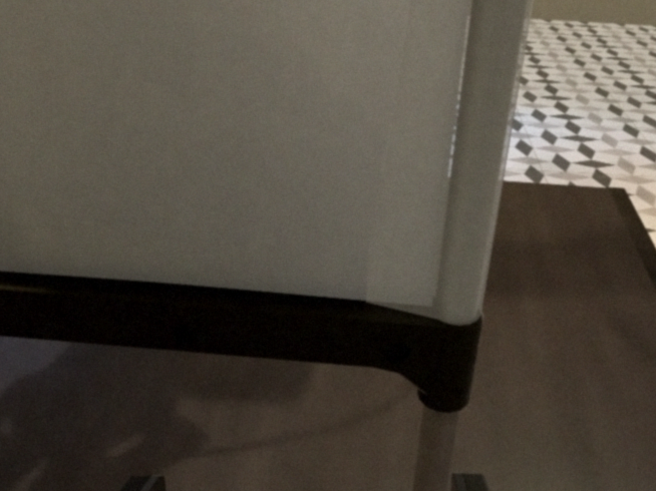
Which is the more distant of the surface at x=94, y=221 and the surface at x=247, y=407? The surface at x=247, y=407.
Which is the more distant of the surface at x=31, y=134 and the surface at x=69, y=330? The surface at x=69, y=330.
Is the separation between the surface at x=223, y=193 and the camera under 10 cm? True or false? false
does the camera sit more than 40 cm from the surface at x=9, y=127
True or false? false
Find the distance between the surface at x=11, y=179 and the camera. 22.4 cm or so.
